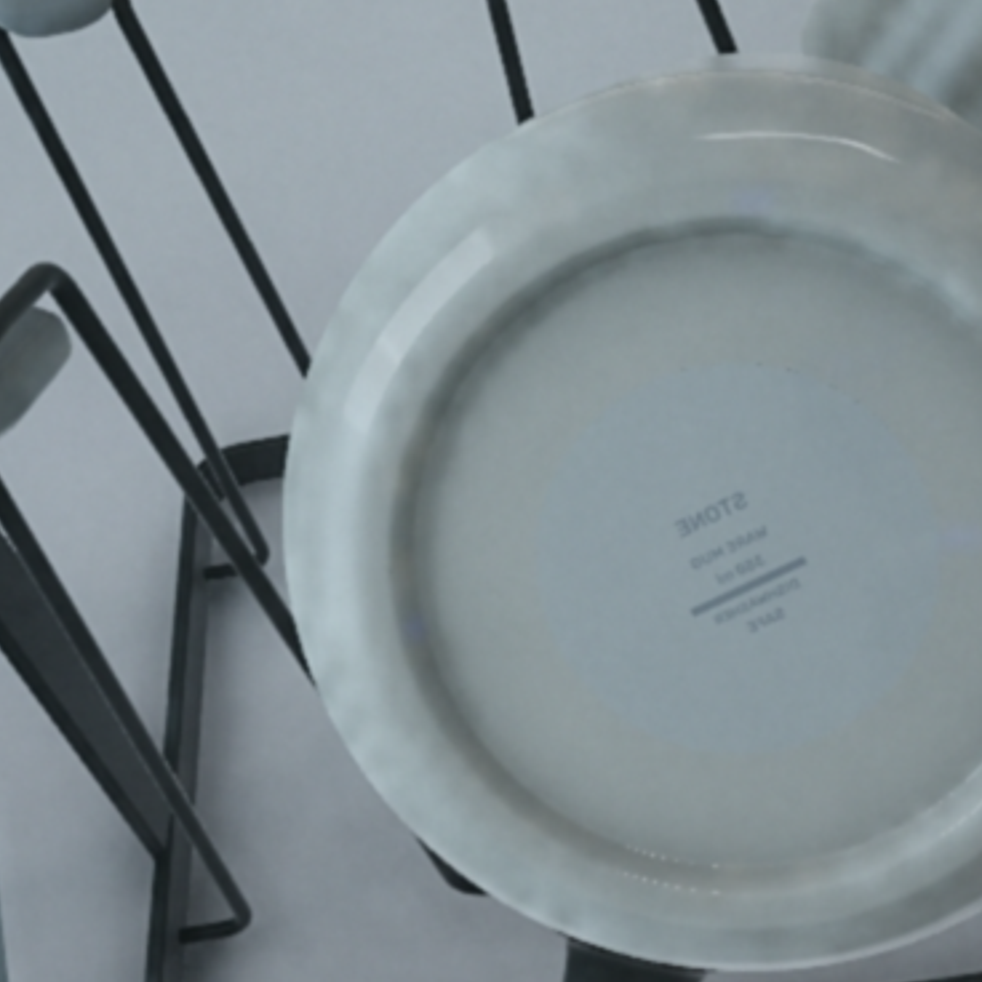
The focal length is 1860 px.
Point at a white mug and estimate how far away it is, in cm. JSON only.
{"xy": [575, 583], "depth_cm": 17.2}
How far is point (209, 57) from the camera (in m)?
0.485
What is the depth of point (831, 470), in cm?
16.8
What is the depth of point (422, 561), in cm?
17.3
